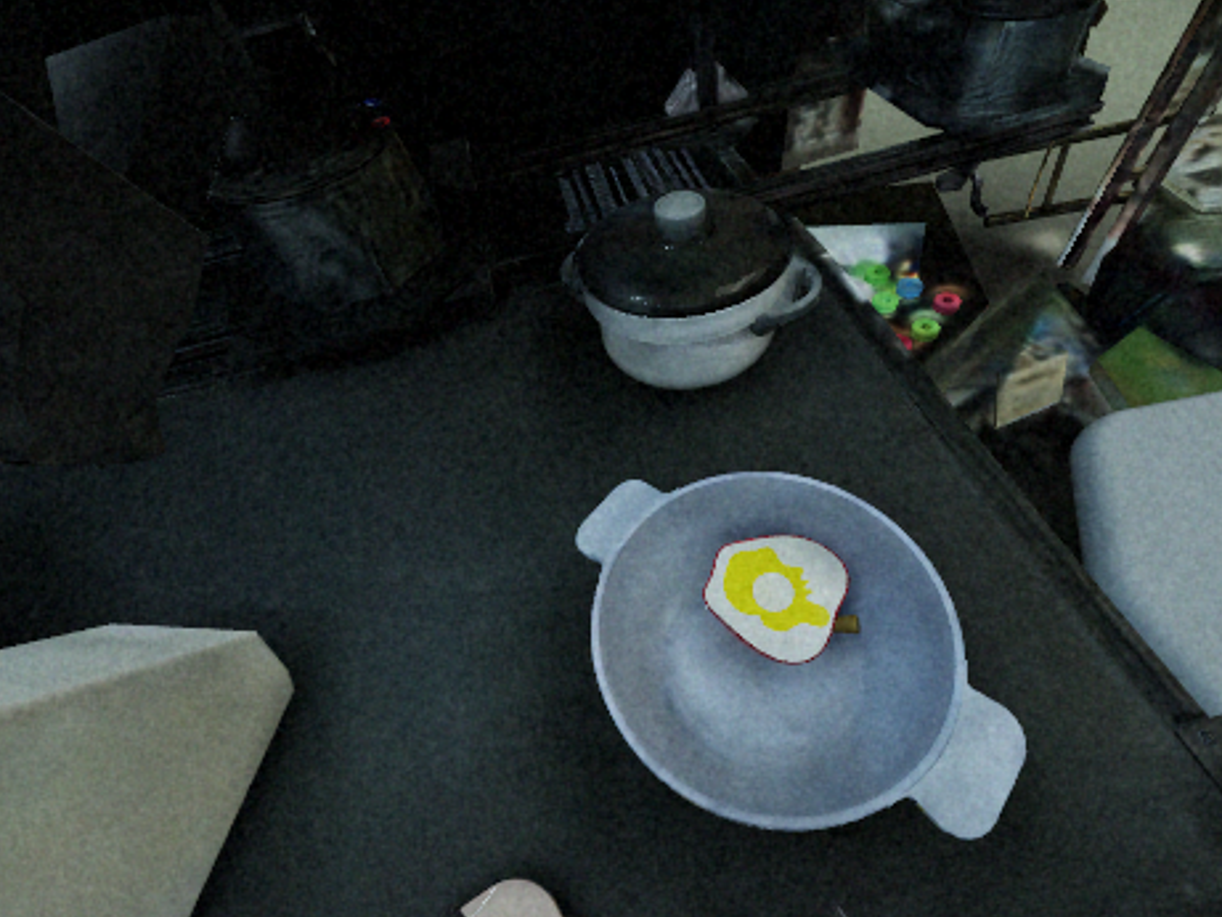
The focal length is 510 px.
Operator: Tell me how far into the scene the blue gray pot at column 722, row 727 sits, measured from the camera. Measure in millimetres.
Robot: Maybe 201 millimetres.
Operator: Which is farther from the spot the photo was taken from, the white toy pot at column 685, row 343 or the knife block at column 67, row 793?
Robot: Farther: the white toy pot
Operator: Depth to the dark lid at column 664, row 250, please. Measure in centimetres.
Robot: The depth is 26.5 centimetres.
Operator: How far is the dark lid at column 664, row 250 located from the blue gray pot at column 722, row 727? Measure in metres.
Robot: They're about 0.226 metres apart.
